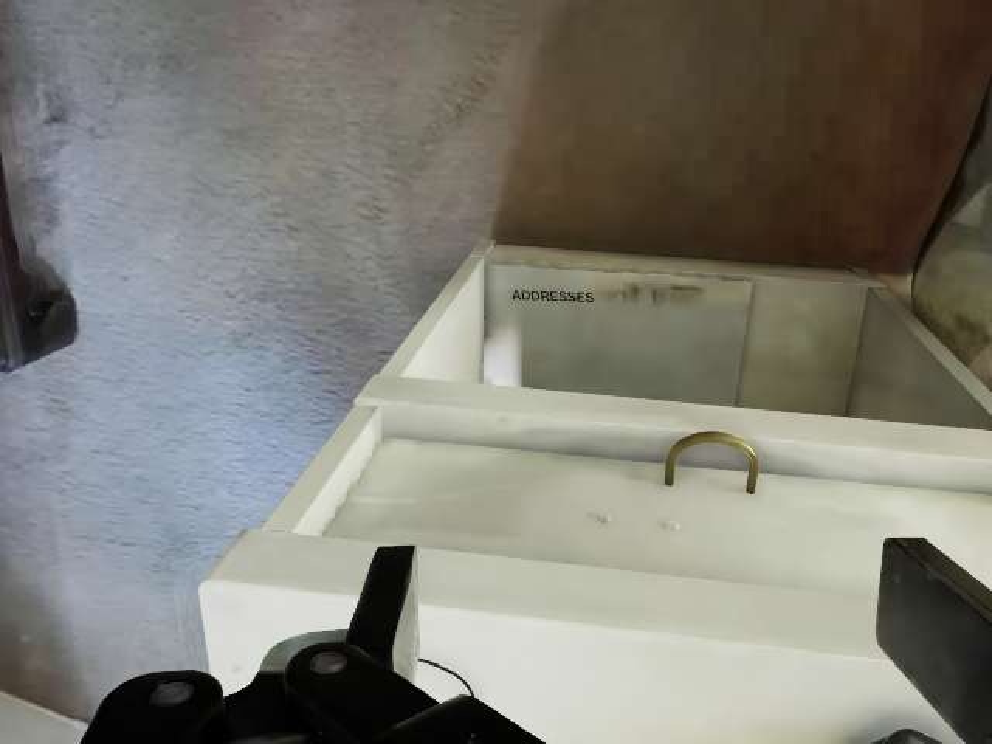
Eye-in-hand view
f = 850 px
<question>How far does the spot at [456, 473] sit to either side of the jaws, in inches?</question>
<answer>Should be 1.9 inches to the left.</answer>
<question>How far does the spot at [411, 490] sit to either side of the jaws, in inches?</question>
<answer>Should be 2.9 inches to the left.</answer>
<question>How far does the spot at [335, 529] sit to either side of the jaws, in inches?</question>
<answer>Should be 4.3 inches to the left.</answer>
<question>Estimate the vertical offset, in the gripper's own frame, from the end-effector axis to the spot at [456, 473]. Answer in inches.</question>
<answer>It's 3.8 inches down.</answer>
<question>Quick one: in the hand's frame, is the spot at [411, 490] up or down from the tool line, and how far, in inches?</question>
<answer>Shift 3.9 inches down.</answer>
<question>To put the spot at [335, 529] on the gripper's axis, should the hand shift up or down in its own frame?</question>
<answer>It's down.</answer>
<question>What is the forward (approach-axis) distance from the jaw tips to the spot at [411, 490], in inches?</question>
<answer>11.8 inches from the fingertips.</answer>
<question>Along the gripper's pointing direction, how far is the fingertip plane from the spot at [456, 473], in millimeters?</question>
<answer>The spot at [456, 473] is 321 millimeters ahead.</answer>
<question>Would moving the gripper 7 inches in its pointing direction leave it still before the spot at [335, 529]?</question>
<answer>yes</answer>
